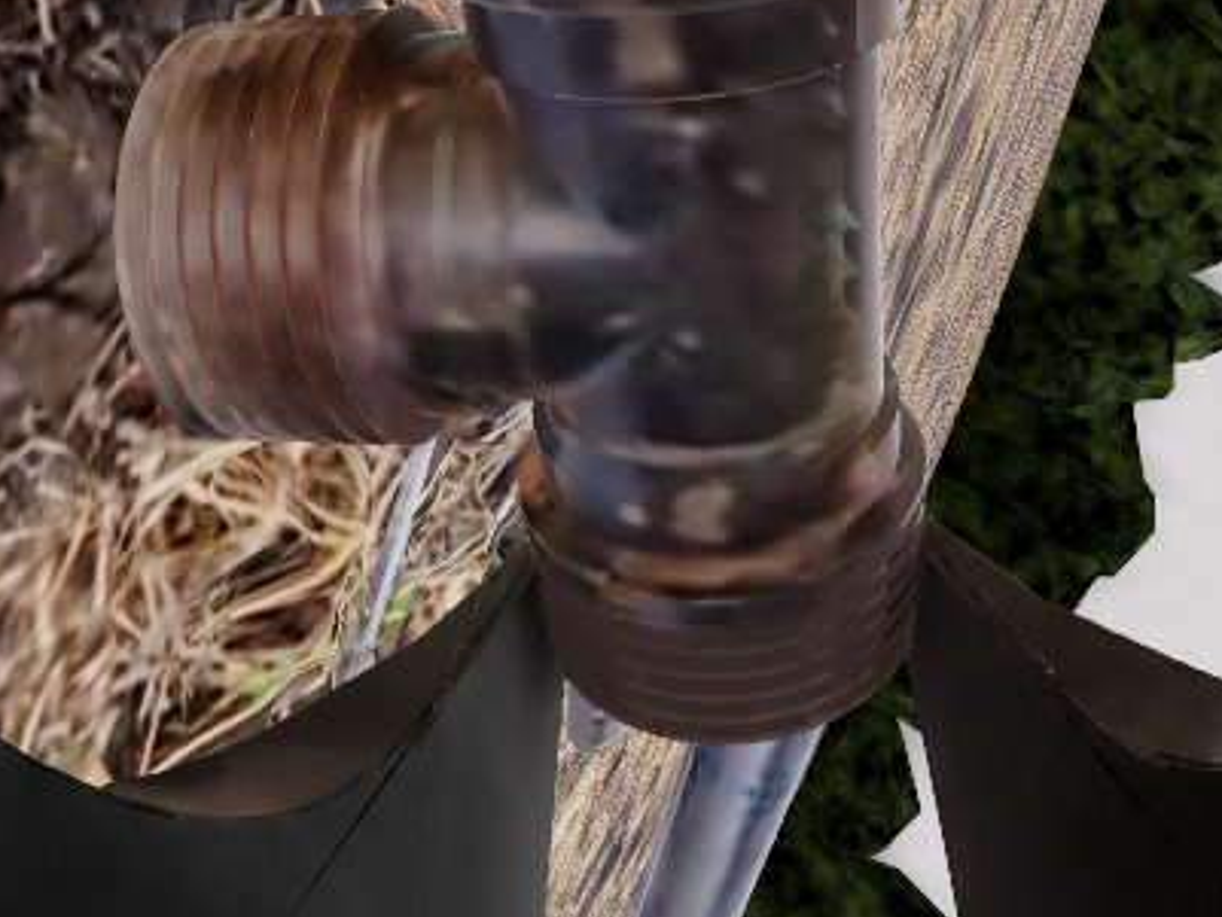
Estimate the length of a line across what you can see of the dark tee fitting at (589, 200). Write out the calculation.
Actual size ~ 6.8 cm
Edges: (116, 196), (880, 204)
Size in the image = sqrt((880 - 116)**2 + (204 - 196)**2) = 764 px
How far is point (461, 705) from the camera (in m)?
0.10
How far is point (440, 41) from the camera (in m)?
0.11
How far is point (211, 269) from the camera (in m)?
0.10
